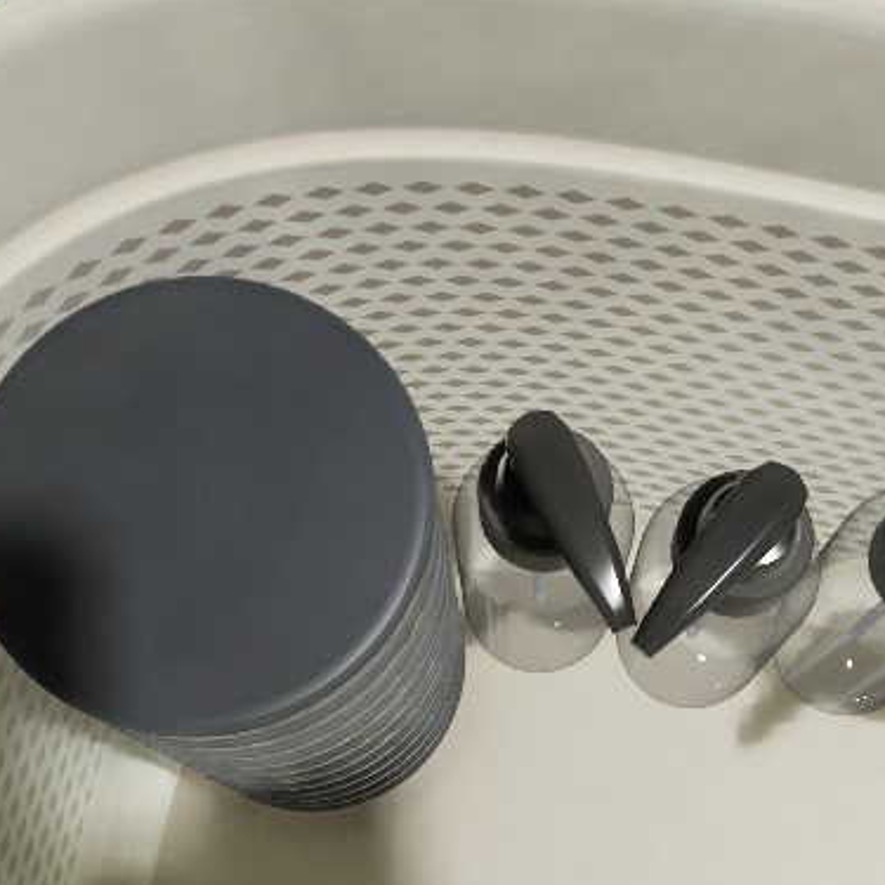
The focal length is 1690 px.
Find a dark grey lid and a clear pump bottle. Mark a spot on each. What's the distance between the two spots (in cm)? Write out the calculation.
Dark grey lid: pixel (152, 428), depth ≈ 27.6 cm
Clear pump bottle: pixel (551, 591), depth ≈ 35.1 cm
Offset in the image plane ≈ 7.1 cm
Depth offset = 35.1 - 27.6 = 7.5 cm
Total distance = sqrt(offset in the image plane^2 + depth offset^2) = sqrt(7.1^2 + 7.5^2) = 10.3 cm
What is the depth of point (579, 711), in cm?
44.6
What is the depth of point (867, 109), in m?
0.276
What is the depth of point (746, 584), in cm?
33.2
